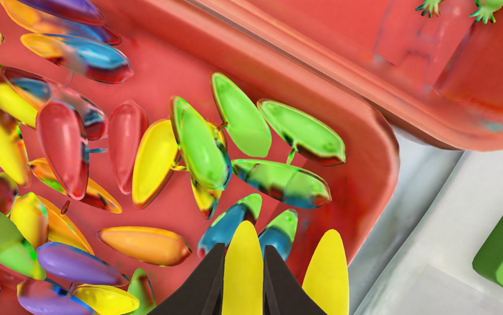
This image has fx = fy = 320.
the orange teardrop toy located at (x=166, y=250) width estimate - 1.9 centimeters
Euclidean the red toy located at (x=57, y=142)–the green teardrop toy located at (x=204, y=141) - 7.3 centimeters
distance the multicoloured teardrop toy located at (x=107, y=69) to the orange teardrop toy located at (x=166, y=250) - 10.1 centimeters
